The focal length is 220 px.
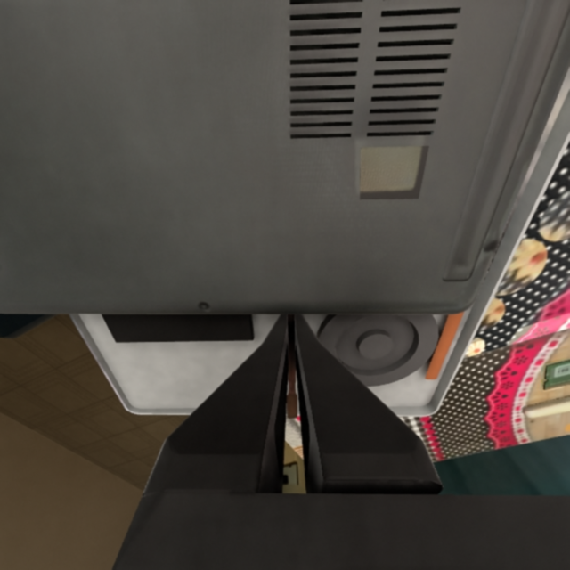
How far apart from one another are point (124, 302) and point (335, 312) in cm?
9.6

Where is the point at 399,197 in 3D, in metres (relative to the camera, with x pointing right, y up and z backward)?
(0.040, 0.031, -0.079)

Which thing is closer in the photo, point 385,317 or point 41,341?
point 385,317

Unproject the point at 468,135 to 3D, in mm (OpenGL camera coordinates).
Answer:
(58, 47, -71)

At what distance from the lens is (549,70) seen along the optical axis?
0.208 feet

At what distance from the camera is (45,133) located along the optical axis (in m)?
0.07

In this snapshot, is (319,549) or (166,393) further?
(166,393)

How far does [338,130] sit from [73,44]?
0.265ft

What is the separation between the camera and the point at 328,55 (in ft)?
0.21

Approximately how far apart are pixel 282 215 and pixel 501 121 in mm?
73

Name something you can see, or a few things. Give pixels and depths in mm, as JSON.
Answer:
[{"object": "green memory module", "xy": [558, 378], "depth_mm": 171}]

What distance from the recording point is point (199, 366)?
0.15 metres

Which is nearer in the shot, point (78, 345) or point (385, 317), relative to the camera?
point (385, 317)

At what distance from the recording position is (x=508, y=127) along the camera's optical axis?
6.9 cm

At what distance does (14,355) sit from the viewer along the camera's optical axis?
121.0cm

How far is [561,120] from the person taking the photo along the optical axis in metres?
0.09

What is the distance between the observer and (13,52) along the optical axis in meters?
0.07

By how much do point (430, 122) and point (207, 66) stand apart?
7.0 centimetres
